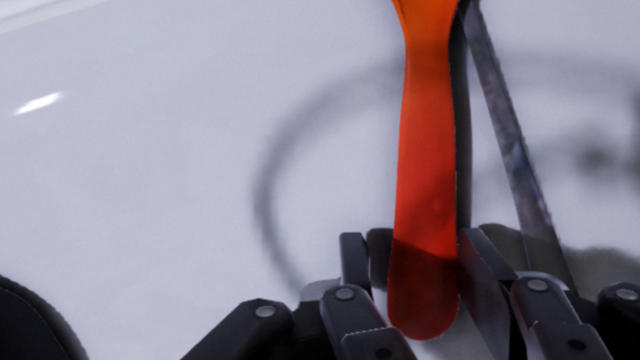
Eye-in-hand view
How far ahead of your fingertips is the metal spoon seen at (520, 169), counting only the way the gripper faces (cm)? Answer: 0.7cm or so.
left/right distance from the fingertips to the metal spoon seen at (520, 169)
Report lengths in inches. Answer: Maybe 1.5in right.
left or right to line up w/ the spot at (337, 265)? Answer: I'm going with left.
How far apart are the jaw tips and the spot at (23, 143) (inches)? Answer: The gap is 5.2in.
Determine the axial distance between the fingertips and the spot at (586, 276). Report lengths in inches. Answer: 0.4in forward.
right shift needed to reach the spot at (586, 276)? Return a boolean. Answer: true
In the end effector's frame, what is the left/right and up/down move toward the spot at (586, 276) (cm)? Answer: Go 6.5cm right and 1.2cm down.
